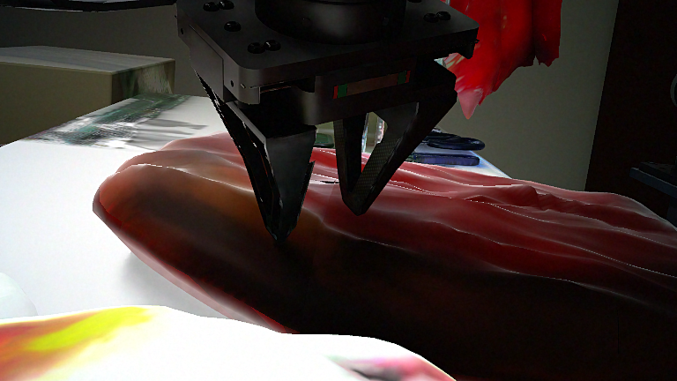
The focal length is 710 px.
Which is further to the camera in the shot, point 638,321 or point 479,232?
point 479,232

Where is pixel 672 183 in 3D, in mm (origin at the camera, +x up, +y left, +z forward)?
(8, -403, 851)

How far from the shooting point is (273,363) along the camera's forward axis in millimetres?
209

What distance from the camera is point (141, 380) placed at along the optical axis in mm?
193

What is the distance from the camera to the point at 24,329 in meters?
0.220

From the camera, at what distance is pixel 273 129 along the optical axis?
249 mm

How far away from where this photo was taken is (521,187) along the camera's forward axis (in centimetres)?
45.7

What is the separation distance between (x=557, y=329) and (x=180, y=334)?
0.155m

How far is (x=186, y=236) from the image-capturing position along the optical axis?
322 mm

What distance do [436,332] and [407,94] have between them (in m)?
0.099

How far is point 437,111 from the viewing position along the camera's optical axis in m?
0.285

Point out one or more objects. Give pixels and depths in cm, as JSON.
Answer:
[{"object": "black handled scissors", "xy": [446, 139], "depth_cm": 103.2}]

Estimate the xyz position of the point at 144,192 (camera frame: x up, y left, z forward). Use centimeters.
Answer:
(-0.1, 9.5, 34.5)

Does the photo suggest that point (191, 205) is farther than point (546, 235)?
No

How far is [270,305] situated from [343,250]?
0.143 ft

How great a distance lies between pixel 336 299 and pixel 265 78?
0.112 m

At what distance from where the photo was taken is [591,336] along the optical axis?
0.928 ft

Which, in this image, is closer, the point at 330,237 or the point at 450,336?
the point at 450,336
